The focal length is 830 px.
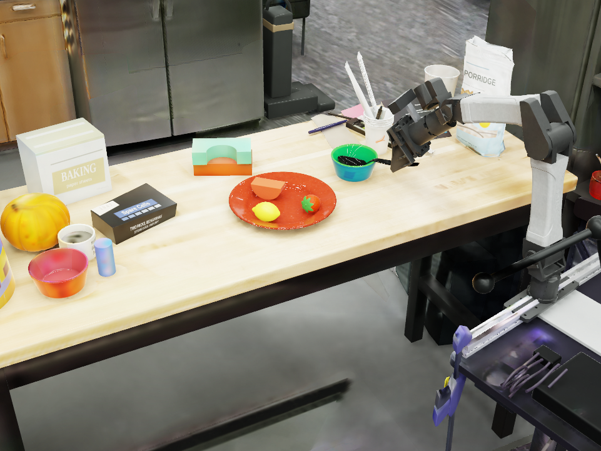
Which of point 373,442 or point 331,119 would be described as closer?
point 331,119

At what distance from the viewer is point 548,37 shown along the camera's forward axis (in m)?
2.453

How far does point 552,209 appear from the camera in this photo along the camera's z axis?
5.693ft

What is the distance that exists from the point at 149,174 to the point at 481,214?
2.767 ft

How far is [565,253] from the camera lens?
274.1 cm

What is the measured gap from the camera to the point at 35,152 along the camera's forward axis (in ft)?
6.227

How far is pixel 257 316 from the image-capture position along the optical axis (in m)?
3.173

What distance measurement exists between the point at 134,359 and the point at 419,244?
4.465 feet

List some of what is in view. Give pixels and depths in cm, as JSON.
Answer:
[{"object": "red bowl", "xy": [69, 265], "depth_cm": 176.8}, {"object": "yellow pumpkin", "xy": [34, 231], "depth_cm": 178.6}, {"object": "white baking box", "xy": [49, 154], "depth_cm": 191.6}, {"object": "black box", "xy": [129, 209], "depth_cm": 191.6}]

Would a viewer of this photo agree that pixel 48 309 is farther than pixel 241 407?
No

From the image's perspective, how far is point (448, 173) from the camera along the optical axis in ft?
7.066

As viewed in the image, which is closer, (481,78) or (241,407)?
(481,78)

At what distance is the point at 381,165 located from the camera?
7.166ft

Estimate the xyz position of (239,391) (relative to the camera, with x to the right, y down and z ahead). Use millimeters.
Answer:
(-210, 570, 2839)

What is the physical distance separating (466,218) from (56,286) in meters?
0.968

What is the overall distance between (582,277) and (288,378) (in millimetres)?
1268

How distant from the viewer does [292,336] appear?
3.081m

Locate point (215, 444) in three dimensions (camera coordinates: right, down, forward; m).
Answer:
(-0.271, 0.699, 2.643)
